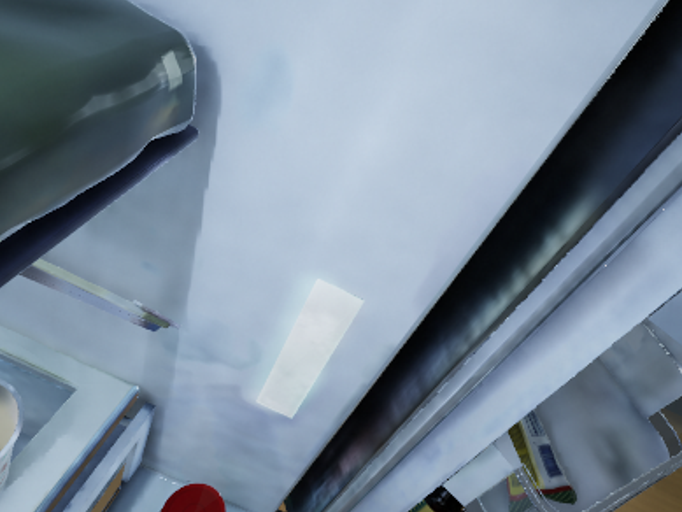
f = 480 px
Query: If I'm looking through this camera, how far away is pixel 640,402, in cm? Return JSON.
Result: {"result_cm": 63.6}
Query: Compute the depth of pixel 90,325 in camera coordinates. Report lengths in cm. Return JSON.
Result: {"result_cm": 52.5}
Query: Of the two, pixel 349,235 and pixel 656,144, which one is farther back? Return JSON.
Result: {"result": "pixel 349,235"}
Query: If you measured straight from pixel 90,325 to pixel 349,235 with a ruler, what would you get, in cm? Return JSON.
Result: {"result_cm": 31.9}
